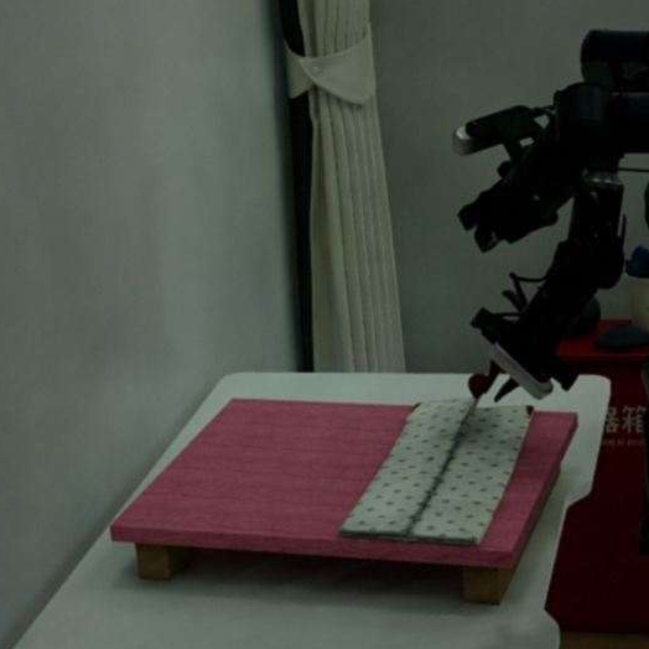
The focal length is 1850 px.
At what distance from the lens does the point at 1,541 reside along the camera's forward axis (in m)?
2.061

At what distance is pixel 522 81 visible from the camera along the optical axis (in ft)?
11.654

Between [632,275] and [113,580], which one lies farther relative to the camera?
[632,275]

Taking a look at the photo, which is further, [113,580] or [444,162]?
[444,162]

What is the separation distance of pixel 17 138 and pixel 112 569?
52.8 cm

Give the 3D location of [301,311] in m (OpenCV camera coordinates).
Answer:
(-0.042, -0.024, 3.420)

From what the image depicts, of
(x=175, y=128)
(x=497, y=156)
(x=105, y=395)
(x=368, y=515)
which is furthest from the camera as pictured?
(x=497, y=156)

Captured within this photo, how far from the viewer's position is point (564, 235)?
3.631 metres

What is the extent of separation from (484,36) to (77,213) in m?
1.449

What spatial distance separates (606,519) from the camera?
346.4 centimetres

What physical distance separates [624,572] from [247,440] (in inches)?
52.54

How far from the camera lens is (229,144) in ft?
9.727

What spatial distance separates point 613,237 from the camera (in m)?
2.149

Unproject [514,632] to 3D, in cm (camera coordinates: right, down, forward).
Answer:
(20.6, 33.3, 199.6)

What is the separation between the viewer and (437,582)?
2.124 metres

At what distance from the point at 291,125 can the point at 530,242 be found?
59.0cm

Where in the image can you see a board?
[269, 450]

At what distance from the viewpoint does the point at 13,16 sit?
209.4 centimetres
